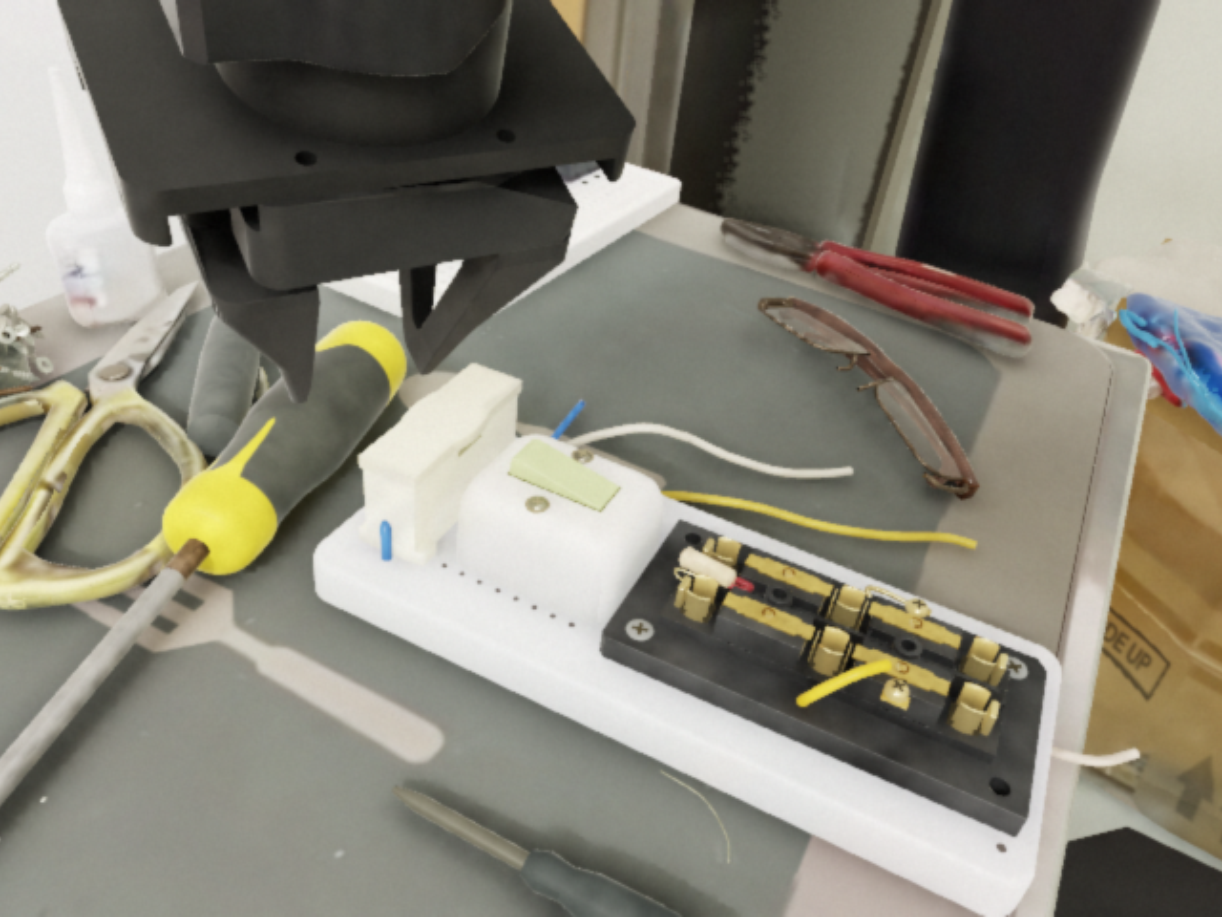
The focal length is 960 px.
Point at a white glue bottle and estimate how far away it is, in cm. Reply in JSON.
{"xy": [107, 281], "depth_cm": 40.7}
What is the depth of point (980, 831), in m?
0.257
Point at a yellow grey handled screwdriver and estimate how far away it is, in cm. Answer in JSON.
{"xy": [287, 440], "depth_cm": 32.7}
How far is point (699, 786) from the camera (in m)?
0.275
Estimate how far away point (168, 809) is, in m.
0.248
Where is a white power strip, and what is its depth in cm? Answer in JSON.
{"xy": [695, 614], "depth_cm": 28.6}
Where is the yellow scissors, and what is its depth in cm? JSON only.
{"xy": [4, 543], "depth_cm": 29.9}
